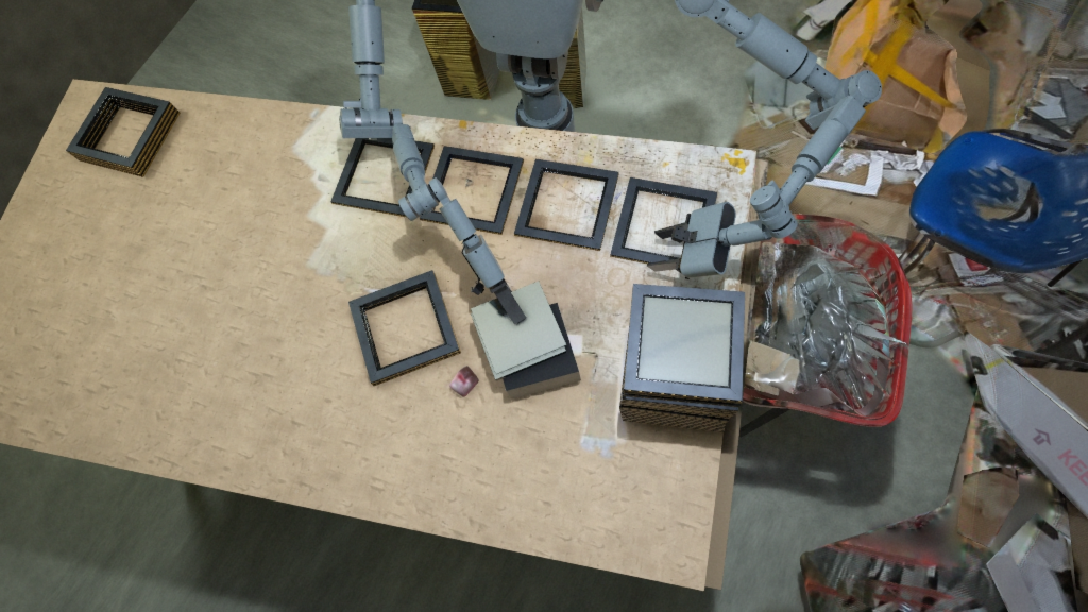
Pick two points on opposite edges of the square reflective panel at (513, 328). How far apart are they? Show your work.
Physical size ≈ 15.9 cm
Opposite edges: (483, 341), (552, 313)
Size in pixels = √((552 - 483)² + (341 - 313)²) = 74 px
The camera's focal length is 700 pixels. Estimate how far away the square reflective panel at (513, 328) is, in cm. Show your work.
Distance = focal length × physical size / size in pixels = 700 × 15.9 / 74 = 150.4 cm
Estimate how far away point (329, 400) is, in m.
1.58
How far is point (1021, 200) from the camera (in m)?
2.19
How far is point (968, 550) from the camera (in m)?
1.98
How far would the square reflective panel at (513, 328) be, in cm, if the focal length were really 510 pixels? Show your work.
Distance = focal length × physical size / size in pixels = 510 × 15.9 / 74 = 109.6 cm
